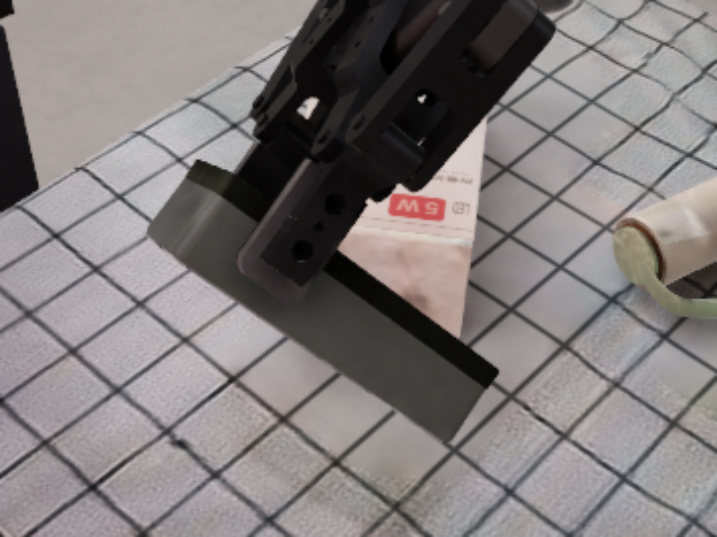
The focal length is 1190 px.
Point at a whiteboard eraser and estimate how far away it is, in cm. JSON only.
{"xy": [413, 378], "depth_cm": 37.0}
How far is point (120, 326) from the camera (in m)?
0.65
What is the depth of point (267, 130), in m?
0.39
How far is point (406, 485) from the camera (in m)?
0.59
